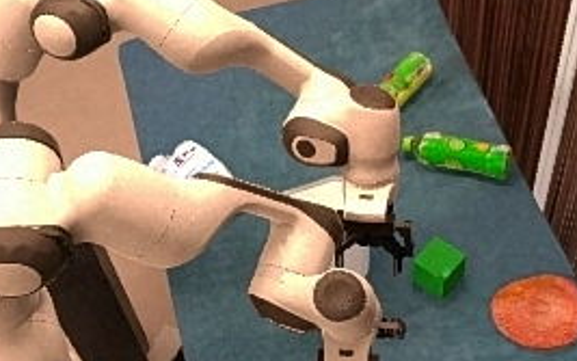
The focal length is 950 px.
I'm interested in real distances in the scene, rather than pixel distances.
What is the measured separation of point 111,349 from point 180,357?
228 mm

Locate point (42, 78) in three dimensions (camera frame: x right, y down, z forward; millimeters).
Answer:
(-801, -329, 3196)

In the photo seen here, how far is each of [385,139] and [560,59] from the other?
0.830 metres

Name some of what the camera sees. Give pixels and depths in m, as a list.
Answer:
- green drink bottle (444, 150): 1.883 m
- round woven coaster (543, 312): 1.699 m

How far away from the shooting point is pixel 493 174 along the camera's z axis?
1.869 m

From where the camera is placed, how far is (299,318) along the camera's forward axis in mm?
1288

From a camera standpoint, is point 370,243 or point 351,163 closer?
point 351,163

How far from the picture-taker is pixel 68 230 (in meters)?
1.096

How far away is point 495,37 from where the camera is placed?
2.344 m

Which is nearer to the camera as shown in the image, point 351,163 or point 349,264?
point 351,163

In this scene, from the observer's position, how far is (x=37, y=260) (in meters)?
1.061

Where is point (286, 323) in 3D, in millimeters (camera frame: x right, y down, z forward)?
(-3, 195, 1296)

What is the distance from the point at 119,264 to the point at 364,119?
149.6 cm

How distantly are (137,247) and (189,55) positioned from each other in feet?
1.250

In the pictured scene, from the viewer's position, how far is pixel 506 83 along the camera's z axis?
239.1cm

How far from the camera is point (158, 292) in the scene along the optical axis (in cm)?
265.8

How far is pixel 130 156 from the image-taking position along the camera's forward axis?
9.719 feet
